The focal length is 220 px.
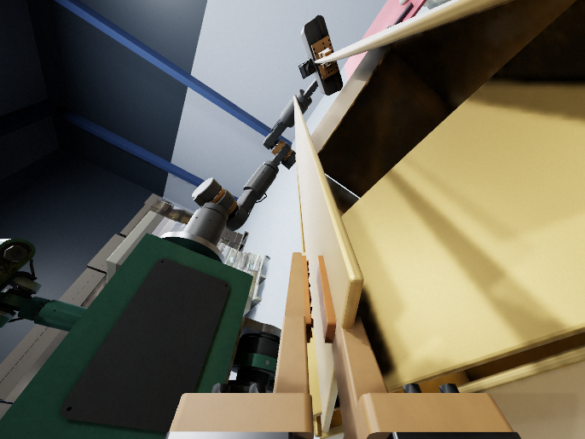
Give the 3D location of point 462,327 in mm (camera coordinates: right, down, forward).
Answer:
(71, 46, 90)

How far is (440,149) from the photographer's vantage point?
151 mm

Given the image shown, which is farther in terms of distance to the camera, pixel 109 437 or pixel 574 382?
pixel 109 437

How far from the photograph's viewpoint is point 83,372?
11.31 inches

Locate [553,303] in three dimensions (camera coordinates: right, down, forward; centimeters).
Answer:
(8.8, 2.8, 7.3)

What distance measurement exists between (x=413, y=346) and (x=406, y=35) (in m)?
0.129

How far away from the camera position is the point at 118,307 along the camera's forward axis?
349mm

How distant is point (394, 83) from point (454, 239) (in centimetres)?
49.6

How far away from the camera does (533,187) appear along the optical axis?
9.5cm

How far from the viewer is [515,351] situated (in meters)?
0.075

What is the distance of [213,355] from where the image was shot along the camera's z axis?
1.243ft

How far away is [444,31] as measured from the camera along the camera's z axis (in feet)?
0.930

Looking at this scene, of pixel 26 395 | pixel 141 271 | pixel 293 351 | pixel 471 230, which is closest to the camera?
pixel 293 351

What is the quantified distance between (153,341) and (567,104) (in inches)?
19.33

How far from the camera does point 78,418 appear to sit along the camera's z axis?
26.4 centimetres

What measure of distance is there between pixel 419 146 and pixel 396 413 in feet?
0.590

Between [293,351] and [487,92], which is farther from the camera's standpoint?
[487,92]

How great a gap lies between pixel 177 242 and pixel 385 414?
0.535 metres

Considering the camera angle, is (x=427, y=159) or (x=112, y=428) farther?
(x=112, y=428)

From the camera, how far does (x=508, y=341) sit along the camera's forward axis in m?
0.077

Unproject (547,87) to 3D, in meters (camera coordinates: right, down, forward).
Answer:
(0.129, -0.067, 0.113)

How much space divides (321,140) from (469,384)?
42.6 cm

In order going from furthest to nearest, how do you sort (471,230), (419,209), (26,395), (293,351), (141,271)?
(141,271) > (26,395) > (419,209) > (471,230) > (293,351)
